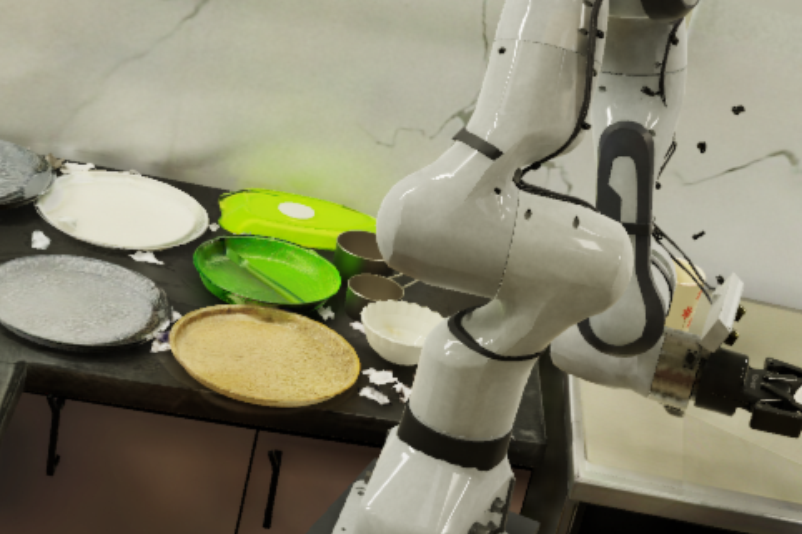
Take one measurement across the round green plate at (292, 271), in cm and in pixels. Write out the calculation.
Actual size ≈ 18.7 cm
Edges: (193, 261), (340, 283)
Size in pixels = √((340 − 193)² + (283 − 261)²) = 149 px
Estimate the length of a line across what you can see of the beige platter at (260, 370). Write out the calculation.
Actual size ≈ 22.2 cm
Edges: (169, 337), (357, 374)
Size in pixels = √((357 − 169)² + (374 − 337)²) = 192 px
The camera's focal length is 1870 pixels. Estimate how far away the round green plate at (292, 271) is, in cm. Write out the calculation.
Depth = focal length × actual size ÷ size in pixels = 1870 × 18.7 ÷ 149 = 234.7 cm
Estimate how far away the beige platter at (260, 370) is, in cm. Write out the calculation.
Depth = focal length × actual size ÷ size in pixels = 1870 × 22.2 ÷ 192 = 216.2 cm
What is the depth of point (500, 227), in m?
1.795
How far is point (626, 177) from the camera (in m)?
2.008
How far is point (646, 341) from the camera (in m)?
2.051
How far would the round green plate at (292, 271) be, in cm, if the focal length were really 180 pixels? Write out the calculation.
Depth = focal length × actual size ÷ size in pixels = 180 × 18.7 ÷ 149 = 22.6 cm
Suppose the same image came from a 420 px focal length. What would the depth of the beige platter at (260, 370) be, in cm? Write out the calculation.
Depth = focal length × actual size ÷ size in pixels = 420 × 22.2 ÷ 192 = 48.6 cm
